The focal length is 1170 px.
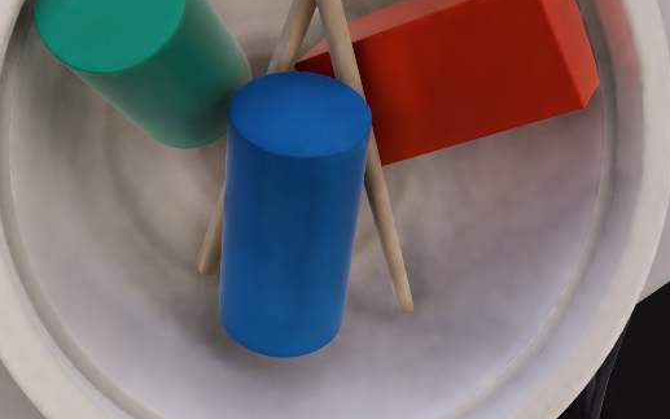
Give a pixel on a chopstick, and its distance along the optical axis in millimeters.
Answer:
(331, 27), 240 millimeters

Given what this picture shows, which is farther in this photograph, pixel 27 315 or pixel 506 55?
pixel 506 55

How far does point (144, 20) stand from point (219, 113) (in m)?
0.045

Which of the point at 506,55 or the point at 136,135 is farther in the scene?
the point at 136,135

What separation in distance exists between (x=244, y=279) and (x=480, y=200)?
0.070 m

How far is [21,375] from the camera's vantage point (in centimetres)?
21.6

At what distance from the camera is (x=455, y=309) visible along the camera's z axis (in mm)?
282

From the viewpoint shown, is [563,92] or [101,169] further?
[101,169]

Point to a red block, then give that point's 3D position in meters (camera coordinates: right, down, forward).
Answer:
(443, 65), at (0.023, -0.030, 0.246)

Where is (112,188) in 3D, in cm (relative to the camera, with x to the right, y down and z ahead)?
(-5.2, -0.5, 27.1)

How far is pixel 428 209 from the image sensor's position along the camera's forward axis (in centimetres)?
29.8

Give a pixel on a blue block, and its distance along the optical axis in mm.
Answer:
[301, 210], 236 mm

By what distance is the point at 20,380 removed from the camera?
0.708ft

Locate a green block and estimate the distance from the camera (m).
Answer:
[123, 47], 0.206 m

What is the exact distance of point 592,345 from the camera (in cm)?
25.8

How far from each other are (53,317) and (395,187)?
0.103 meters

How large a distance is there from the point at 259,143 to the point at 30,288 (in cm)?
5.2

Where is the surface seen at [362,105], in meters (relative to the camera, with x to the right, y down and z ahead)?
(0.006, -0.021, 0.241)

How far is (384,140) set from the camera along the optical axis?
26.0 cm

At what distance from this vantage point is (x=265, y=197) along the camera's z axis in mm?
235

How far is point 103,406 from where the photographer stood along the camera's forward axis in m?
0.224
